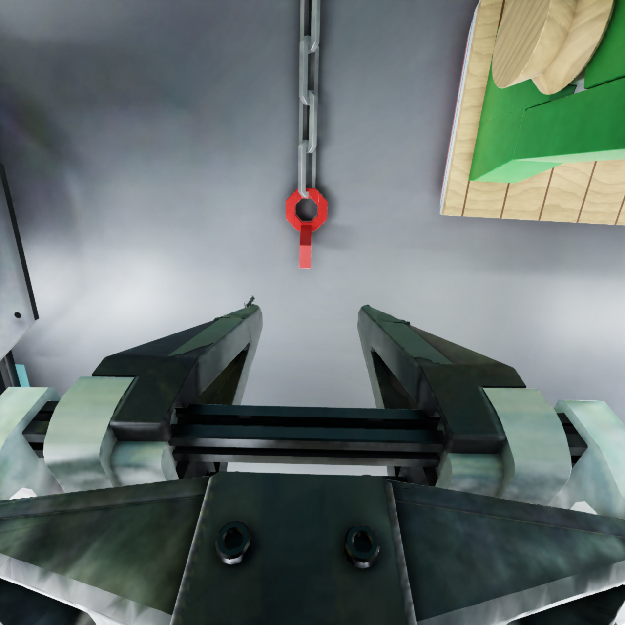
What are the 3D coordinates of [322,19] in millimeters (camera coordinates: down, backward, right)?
(-159, -193, 5)

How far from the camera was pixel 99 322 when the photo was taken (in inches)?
10.03

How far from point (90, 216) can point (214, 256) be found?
0.268 ft

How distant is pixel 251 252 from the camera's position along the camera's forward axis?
237 millimetres

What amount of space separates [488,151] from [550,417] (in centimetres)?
13.6

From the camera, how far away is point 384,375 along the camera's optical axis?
0.441 ft

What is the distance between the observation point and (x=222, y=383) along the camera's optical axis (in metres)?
0.133

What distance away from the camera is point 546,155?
12.4 cm

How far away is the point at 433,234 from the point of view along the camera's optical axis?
0.765 ft

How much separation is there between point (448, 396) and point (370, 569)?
46 millimetres

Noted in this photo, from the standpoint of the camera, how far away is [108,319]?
9.99 inches

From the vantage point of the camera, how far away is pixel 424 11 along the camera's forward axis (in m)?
0.192

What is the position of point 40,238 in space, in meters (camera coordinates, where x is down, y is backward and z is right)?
(-0.049, -0.234, -0.179)

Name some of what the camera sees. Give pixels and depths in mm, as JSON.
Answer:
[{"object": "chain", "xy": [309, 46], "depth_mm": 190}]

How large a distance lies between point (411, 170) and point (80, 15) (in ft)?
0.663

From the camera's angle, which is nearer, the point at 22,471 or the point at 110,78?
the point at 22,471

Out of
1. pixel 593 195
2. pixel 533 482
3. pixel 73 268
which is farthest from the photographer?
pixel 73 268

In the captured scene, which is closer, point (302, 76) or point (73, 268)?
point (302, 76)
